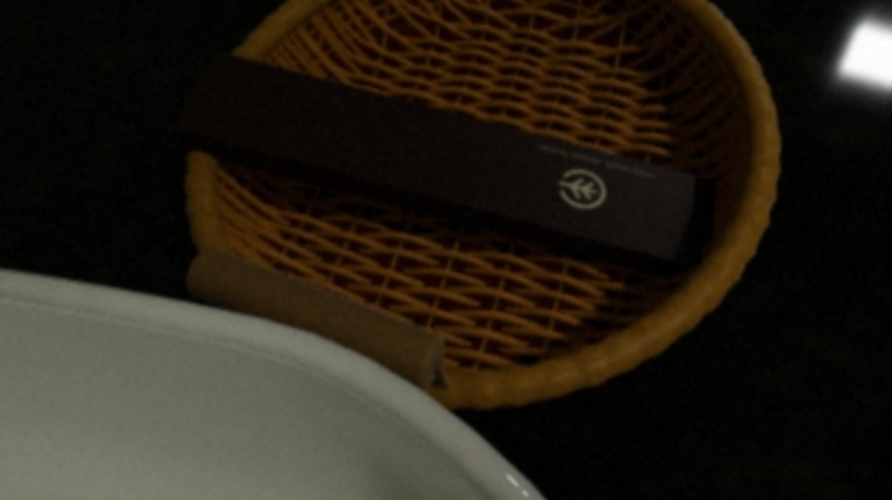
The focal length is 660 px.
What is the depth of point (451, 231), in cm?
25.7
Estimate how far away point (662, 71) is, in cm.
27.5
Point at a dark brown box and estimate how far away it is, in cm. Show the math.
Position in the image: (367, 157)
Edges: (188, 99), (713, 235)
Span in pixels = sqrt((713 - 188)**2 + (235 - 99)**2) = 542 px
True span ~ 18.9 cm
Distance from the camera = focal length * true span / span in pixels = 660 * 18.9 / 542 = 23.0 cm
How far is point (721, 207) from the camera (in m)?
0.233
